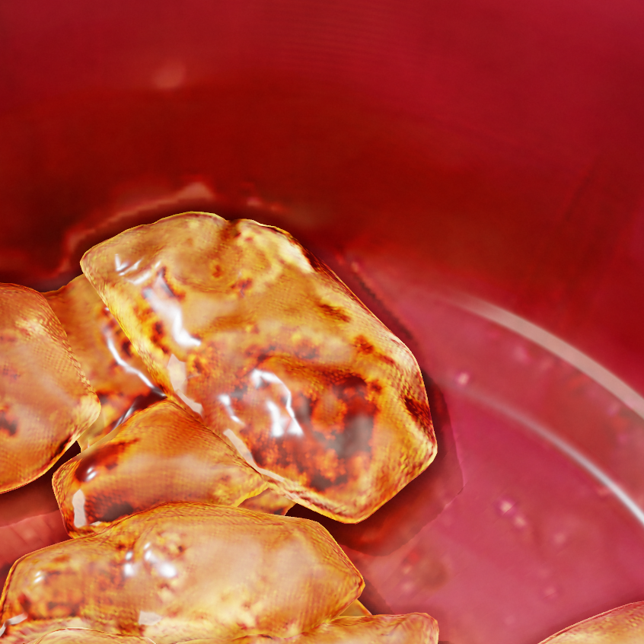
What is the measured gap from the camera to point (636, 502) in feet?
1.87

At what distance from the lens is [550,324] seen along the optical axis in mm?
578

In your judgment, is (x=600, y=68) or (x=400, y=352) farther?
(x=400, y=352)

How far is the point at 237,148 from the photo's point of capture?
0.57 m

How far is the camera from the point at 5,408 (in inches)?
22.09

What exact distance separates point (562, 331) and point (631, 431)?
2.4 cm

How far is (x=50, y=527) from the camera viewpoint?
567mm

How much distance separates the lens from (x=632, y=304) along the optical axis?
0.56 meters

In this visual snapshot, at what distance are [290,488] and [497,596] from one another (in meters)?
0.04

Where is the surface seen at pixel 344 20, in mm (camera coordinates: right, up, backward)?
(4, 56, -552)

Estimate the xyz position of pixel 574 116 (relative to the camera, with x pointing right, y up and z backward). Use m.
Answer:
(0.047, 0.038, -0.548)

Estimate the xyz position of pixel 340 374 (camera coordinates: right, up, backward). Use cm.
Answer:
(0.4, -1.0, -56.7)

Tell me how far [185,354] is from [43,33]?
67mm

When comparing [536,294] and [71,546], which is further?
[536,294]

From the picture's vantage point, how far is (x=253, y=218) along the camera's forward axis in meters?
0.58

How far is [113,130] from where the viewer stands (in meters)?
0.57

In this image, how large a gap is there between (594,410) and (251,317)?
0.07 meters

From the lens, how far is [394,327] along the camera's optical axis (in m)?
0.59

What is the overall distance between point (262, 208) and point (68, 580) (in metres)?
0.09

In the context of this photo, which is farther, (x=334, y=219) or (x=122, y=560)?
(x=334, y=219)

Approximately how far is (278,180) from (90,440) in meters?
0.06
